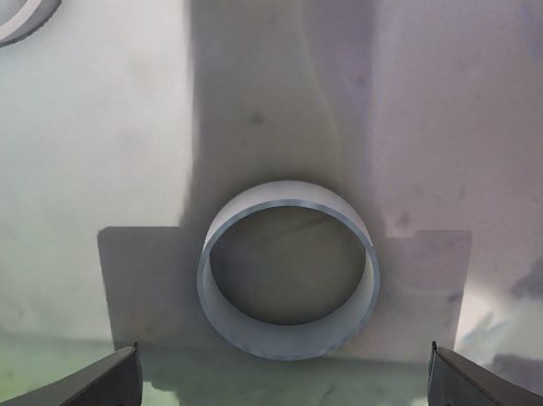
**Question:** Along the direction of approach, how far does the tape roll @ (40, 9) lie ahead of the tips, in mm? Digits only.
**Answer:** 40

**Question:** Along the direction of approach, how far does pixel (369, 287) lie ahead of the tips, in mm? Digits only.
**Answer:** 40

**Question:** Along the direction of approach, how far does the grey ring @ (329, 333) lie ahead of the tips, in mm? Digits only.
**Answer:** 42

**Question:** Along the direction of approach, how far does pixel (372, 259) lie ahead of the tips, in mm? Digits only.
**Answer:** 34

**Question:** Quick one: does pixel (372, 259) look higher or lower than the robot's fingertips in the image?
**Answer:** higher

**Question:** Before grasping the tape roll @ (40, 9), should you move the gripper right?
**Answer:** no

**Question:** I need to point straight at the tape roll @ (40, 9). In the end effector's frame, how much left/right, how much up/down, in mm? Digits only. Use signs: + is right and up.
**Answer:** [-68, 92]

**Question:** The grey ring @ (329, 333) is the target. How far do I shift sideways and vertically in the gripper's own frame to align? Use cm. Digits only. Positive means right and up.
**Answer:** [1.7, -1.6]

